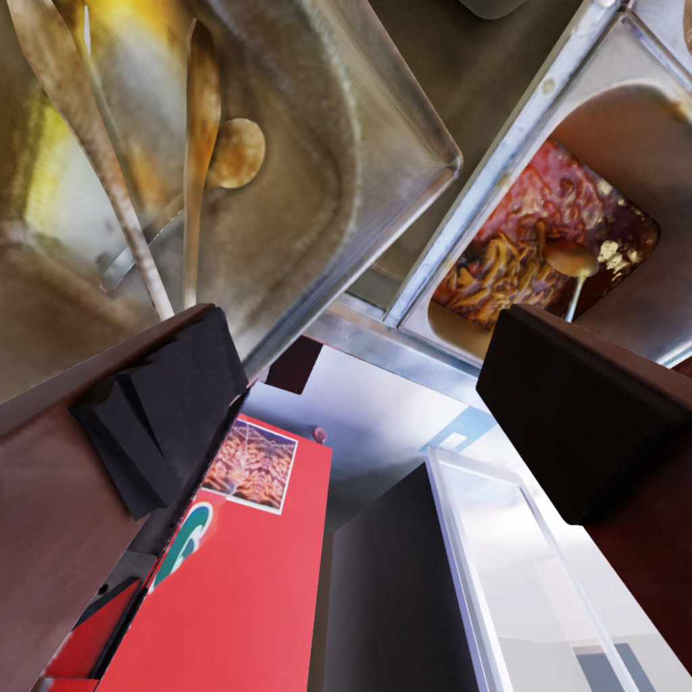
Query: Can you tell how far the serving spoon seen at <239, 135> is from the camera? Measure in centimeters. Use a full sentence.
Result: Looking through the camera, the serving spoon seen at <239, 135> is about 19.2 cm away.
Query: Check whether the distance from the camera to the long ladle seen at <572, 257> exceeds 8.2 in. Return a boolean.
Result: True
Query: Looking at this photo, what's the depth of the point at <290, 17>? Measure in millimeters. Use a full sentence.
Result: The estimated depth of the point at <290, 17> from the camera is 79 mm.
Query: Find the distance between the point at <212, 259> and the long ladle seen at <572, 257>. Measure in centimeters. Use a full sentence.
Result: The long ladle seen at <572, 257> lies at a distance from the point at <212, 259> of about 42.1 cm.
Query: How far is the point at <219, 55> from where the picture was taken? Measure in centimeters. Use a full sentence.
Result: Seen from the camera, the point at <219, 55> lies at a depth of 17.3 cm.
